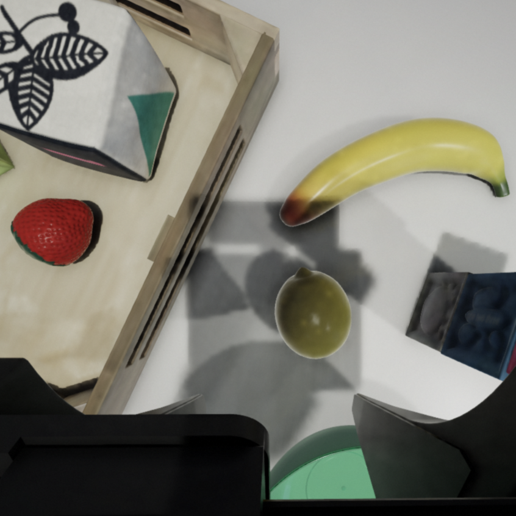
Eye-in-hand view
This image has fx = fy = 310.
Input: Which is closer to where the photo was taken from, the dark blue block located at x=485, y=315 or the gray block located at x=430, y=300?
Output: The dark blue block
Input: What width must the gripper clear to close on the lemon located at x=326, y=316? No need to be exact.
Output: Around 2 in
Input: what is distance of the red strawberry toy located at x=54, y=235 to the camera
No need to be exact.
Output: Around 8 in
